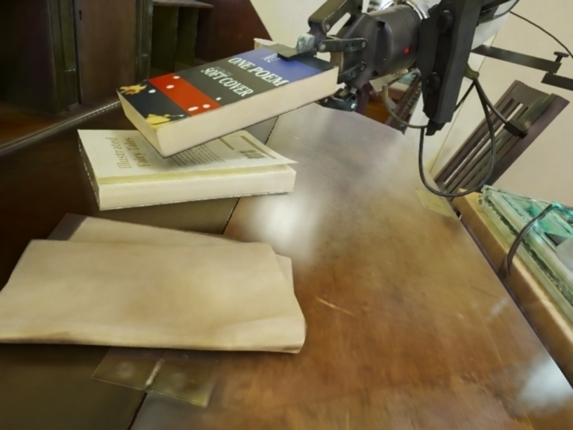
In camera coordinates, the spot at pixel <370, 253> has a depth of 36.4 cm.
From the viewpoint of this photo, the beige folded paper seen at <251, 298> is 22.4 cm away.
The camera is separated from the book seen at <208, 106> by 29.1 cm.
